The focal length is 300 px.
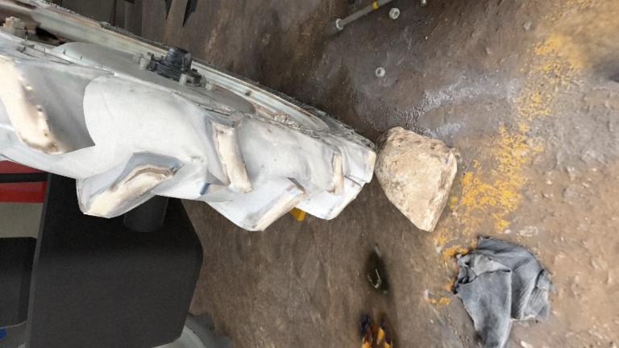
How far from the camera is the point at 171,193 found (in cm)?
31.3

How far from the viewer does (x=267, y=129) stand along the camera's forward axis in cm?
34.8

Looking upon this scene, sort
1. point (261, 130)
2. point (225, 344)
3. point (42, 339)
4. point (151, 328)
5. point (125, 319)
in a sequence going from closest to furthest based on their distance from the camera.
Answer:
1. point (261, 130)
2. point (42, 339)
3. point (125, 319)
4. point (151, 328)
5. point (225, 344)

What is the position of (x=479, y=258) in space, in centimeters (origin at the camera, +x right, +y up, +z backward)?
(29.4, -14.7, -52.4)

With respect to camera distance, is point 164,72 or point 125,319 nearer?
point 164,72

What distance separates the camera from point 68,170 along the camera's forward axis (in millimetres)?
273

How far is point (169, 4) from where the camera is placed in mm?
569

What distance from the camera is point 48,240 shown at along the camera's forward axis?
0.58m

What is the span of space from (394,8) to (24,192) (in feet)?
4.29

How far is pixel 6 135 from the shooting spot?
247 mm

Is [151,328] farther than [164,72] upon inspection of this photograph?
Yes

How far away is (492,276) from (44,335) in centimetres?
82.4

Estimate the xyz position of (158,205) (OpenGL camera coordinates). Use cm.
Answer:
(-34.1, -7.0, -68.2)

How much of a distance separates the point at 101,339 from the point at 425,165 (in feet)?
2.50

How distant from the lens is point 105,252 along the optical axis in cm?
60.0

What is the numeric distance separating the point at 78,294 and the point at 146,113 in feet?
1.68

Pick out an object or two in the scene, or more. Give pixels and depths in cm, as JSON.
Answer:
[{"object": "black wheel hub", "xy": [169, 70], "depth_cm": 57.2}, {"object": "beige stone", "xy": [419, 193], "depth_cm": 55.2}, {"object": "grey rag", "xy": [494, 300], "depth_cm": 50.3}]

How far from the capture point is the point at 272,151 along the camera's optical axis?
0.34m
